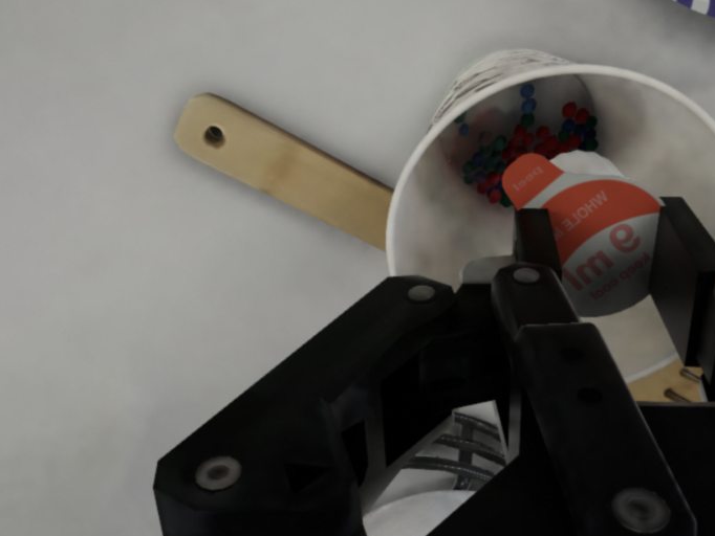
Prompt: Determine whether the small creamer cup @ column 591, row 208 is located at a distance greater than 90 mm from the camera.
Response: Yes

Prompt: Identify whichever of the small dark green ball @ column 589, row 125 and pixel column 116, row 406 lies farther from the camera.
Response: Pixel column 116, row 406

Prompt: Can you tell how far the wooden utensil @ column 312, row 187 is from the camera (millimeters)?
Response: 284 mm

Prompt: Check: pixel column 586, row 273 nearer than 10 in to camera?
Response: Yes

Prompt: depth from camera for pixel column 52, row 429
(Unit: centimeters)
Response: 36.2 cm

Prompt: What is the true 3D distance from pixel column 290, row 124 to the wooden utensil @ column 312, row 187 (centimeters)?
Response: 2.6 cm

